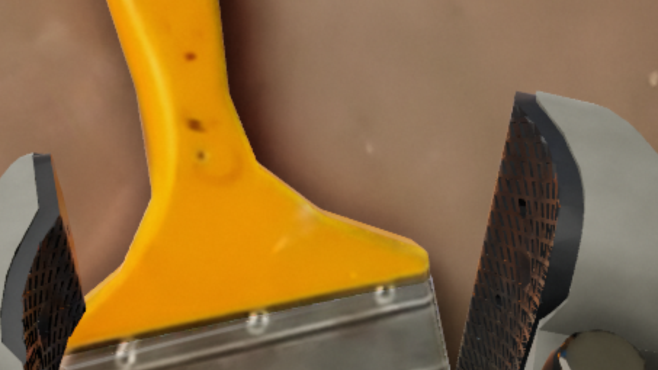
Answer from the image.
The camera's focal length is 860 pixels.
Input: distance camera the spot at (573,148)
Give it in cm. No need to be exact.
Output: Approximately 9 cm
Input: Estimate how far from the lens the spot at (480,357) is. Give it in cm. No need to be exact.
Output: Approximately 13 cm
Input: Need the closer of the spot at (509,240) and the spot at (618,240) to the camera.
Output: The spot at (618,240)
Input: Tell me how far into the scene the spot at (519,306) sits, measured from the camera. Give it in cm. No need to be exact.
Output: Approximately 11 cm
Input: Checking: how far is the spot at (15,260) from my camera right now (cm)? No need to be exact.
Output: Approximately 10 cm
